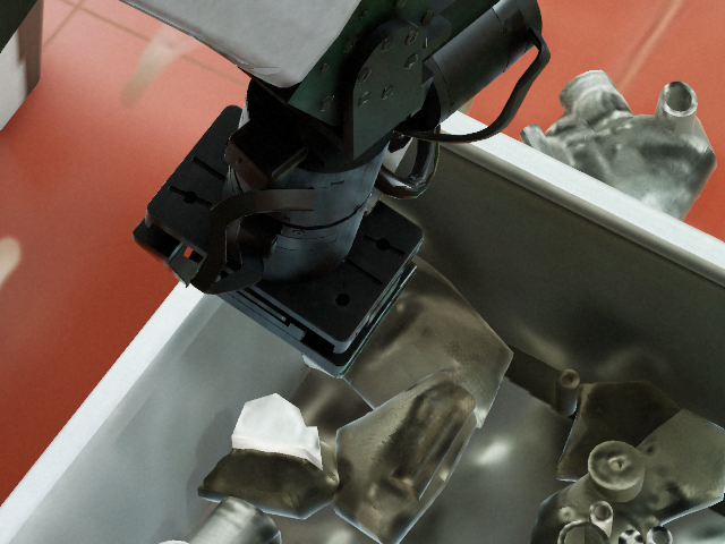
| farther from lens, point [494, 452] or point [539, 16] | Point [494, 452]. |
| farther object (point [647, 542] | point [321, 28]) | Point [647, 542]. |
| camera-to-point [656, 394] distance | 48.6 in. |
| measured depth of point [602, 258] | 47.2 in. |
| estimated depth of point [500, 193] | 47.6 in. |
